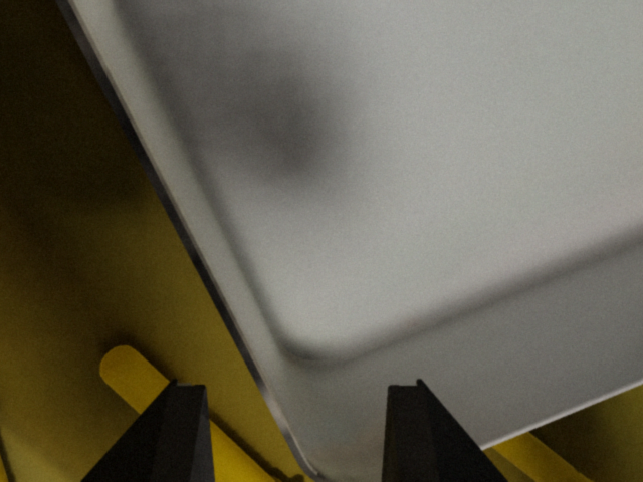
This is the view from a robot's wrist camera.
What distance is pixel (235, 237) from the camera at? Reply in plain English.
Answer: 0.21 m.
camera to pixel (194, 90) distance pls
Reply in plain English.
Answer: Somewhere near 0.19 m.
How far back from the lens is pixel (290, 72)? Reply in plain English.
Answer: The camera is 0.19 m from pixel (290, 72).
How far off is pixel (440, 351) from pixel (235, 237)? Reply in plain English.
Answer: Close to 0.07 m.
In the actual world, pixel (290, 72) is how far from pixel (98, 43)? Reply in plain English.
Answer: It comes to 0.06 m.
Length of the straight line joining pixel (537, 133) and pixel (129, 389)? Reply in plain English.
Answer: approx 0.13 m
